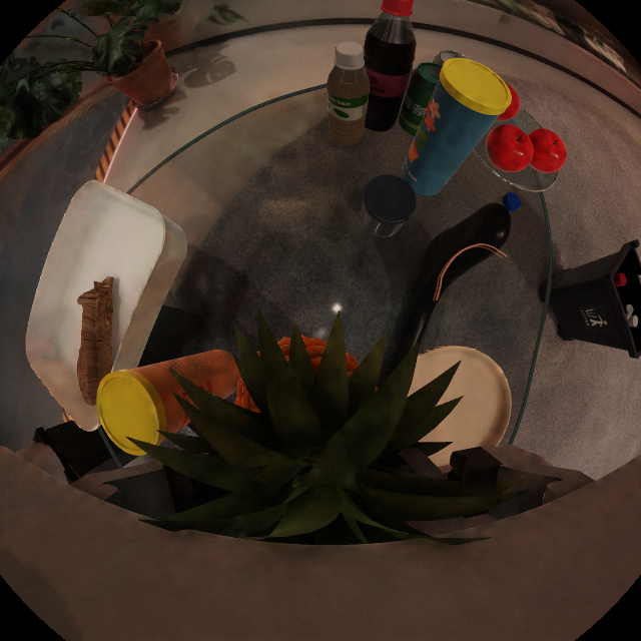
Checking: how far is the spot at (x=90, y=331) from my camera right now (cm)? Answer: Depth: 32.8 cm.
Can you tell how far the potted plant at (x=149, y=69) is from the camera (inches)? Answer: Around 23.9 in.
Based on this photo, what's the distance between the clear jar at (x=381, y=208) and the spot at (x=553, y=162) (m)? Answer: I'd say 0.320 m.
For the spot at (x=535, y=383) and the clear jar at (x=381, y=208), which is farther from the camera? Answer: It's the spot at (x=535, y=383).
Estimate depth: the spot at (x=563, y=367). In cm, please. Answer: Approximately 70.0 cm.
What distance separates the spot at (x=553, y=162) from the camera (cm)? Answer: Maybe 28.2 cm.
